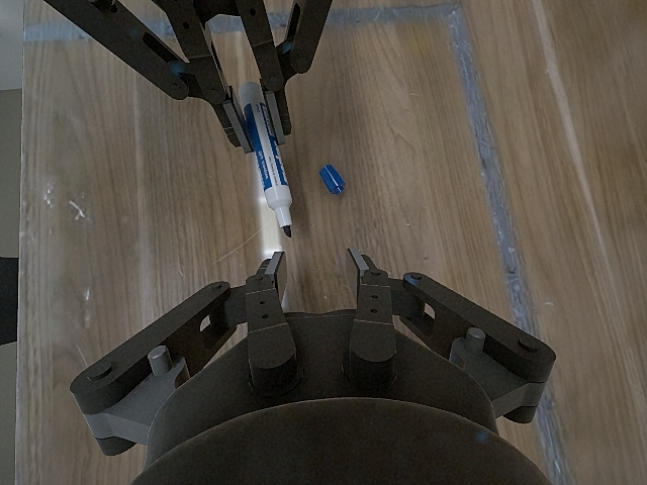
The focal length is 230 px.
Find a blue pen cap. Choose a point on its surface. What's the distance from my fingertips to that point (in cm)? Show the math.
Where the fingertips would meet: at (316, 266), depth ≈ 15.6 cm
Blue pen cap: at (330, 179), depth ≈ 21.5 cm
Ahead = object depth − fingertip depth = 21.5 − 15.6 = 5.9 cm
Right of the fingertips ≈ 1.1 cm
Down from the fingertips ≈ -7.5 cm
Distance = √(ahead² + right² + down²) = √(5.9² + 1.1² + (-7.5)²) = 9.6 cm
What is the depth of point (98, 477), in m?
0.195
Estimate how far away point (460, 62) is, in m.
0.253
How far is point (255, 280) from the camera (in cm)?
11.1
